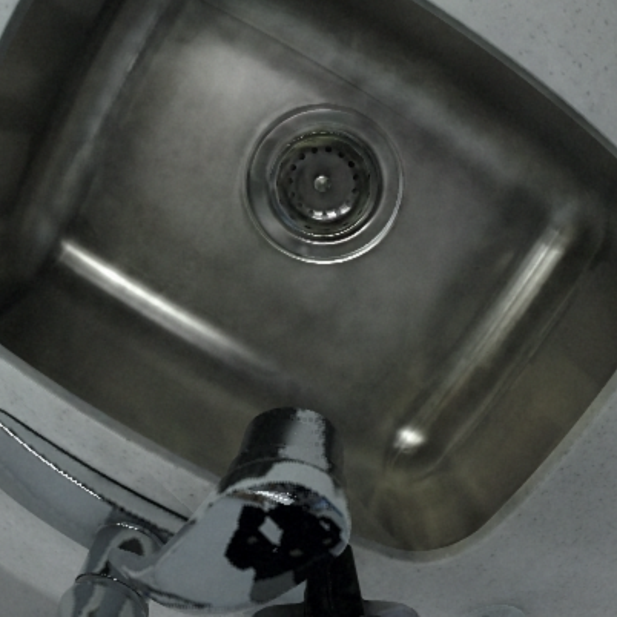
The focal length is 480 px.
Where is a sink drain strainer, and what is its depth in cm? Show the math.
Pixel: (320, 172)
Edges: (323, 131), (323, 239)
Size in the image = 239 - 131 = 108 px
Physical size: about 8.1 cm
Depth = focal length * physical size / size in the image = 480 * 8.1 / 108 = 36.0 cm
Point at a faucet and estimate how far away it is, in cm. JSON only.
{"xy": [301, 485], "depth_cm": 7.1}
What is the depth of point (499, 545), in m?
0.257
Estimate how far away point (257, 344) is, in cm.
38.2
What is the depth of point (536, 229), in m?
0.361
